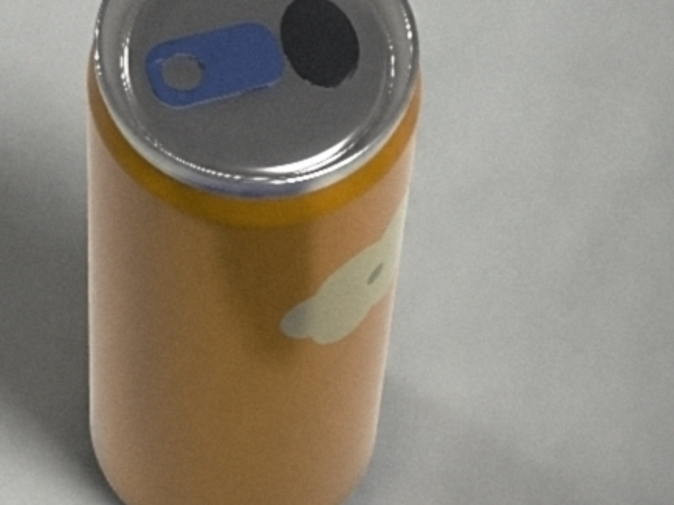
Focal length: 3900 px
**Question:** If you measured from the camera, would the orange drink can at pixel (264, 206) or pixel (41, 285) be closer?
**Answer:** orange drink can at pixel (264, 206)

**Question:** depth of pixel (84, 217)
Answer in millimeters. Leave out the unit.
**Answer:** 817

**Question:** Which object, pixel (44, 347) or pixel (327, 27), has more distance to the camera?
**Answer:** pixel (44, 347)

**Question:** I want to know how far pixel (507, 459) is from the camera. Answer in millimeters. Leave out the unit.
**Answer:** 795

